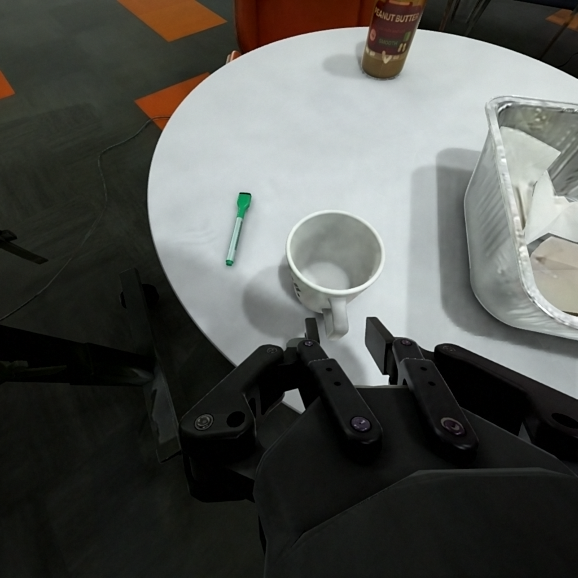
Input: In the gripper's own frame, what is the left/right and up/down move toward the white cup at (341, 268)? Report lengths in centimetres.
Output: To center the white cup at (341, 268) on the tool axis, the gripper moves 2.8 centimetres right and 1.8 centimetres up.
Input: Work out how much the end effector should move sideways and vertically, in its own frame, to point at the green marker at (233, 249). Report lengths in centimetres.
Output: In the end effector's frame, pointing the fingers straight at the green marker at (233, 249) calls for a shift of 11.4 centimetres left and 4.0 centimetres up.
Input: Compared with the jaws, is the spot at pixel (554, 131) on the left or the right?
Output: I'd say right.
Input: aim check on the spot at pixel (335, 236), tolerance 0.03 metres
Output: no
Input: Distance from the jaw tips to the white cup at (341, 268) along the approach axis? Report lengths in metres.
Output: 0.152 metres forward.
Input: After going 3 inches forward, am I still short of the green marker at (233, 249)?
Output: yes
